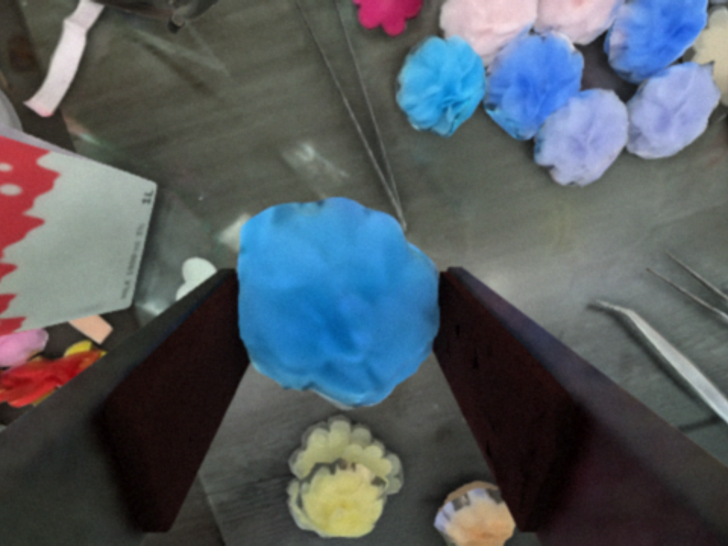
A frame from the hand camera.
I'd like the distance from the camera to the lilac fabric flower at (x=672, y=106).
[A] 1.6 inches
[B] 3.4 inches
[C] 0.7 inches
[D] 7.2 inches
D
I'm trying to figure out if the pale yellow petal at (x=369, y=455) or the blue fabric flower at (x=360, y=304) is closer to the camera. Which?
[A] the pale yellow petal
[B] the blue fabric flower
B
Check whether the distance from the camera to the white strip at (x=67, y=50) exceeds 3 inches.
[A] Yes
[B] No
A
